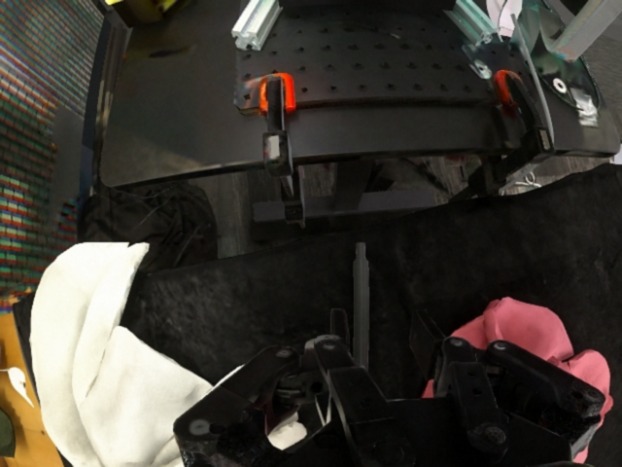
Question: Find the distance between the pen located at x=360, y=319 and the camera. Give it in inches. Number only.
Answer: 7.7

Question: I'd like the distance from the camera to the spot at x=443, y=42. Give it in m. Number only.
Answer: 0.257

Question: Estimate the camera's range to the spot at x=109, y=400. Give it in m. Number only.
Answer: 0.165

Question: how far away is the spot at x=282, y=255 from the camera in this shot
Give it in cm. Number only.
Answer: 21.6

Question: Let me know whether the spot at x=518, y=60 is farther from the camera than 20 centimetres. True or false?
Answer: true

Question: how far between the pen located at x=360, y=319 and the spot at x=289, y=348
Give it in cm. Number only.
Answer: 9.1

